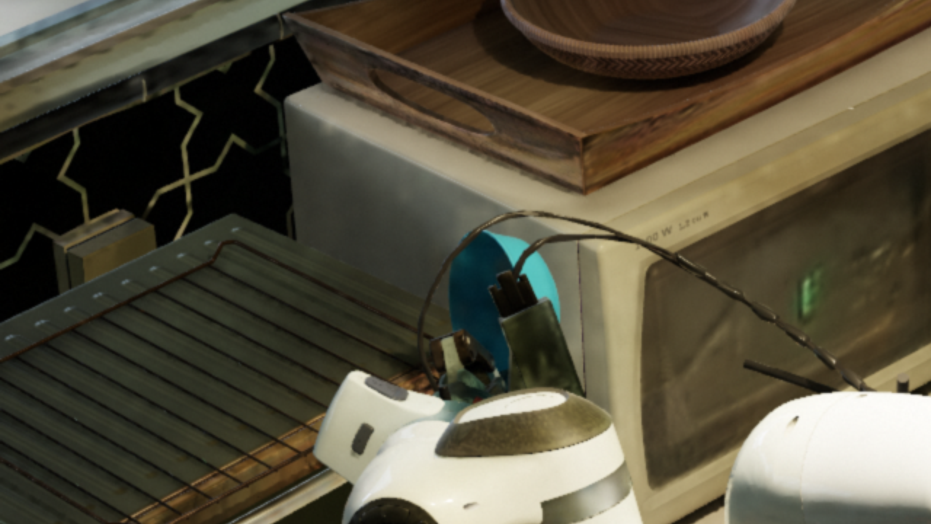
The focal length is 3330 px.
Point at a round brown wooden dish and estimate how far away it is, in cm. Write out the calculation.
Pixel: (661, 24)
Opposite edges: (502, 2), (793, 2)
Size in the image = 793 - 502 = 291 px
Actual size ≈ 24.5 cm
Distance from the camera = focal length × actual size / size in the image = 3330 × 24.5 / 291 = 280.4 cm
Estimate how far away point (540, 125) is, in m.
2.592
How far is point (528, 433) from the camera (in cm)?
205.3
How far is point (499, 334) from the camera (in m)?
2.415
